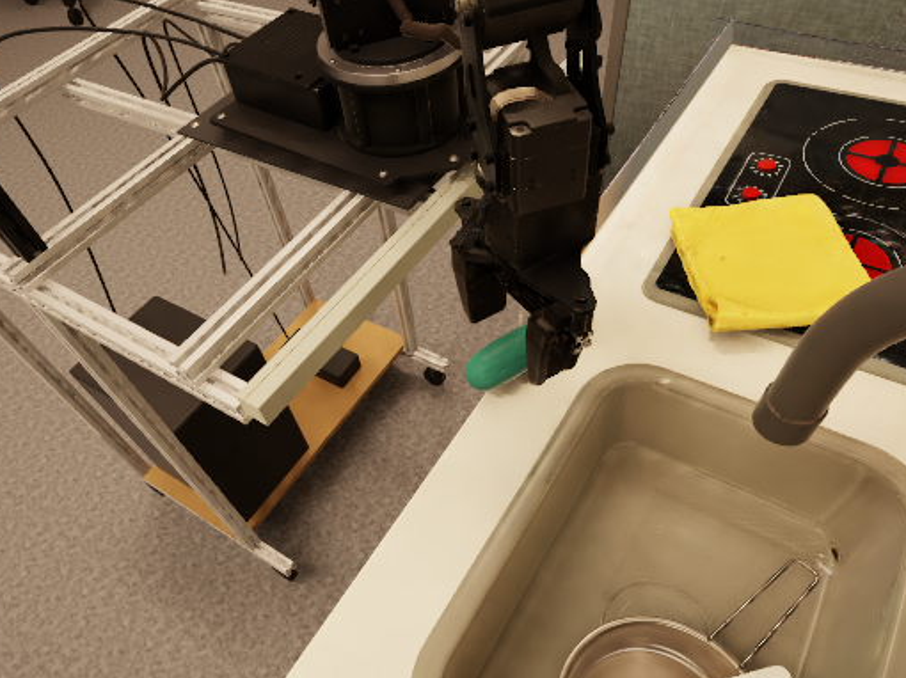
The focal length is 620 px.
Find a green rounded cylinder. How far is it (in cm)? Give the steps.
Pixel: (498, 354)
Edge pixels: (491, 342), (512, 379)
Apparent size = √((512 − 491)² + (379 − 342)²) = 43 px
True size ≈ 2.4 cm
Depth = focal length × true size / apparent size = 620 × 2.4 / 43 = 34.6 cm
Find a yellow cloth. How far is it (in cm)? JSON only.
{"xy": [766, 263], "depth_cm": 38.6}
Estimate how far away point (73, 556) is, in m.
1.053
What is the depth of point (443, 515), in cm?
32.5
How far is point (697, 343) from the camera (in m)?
0.371
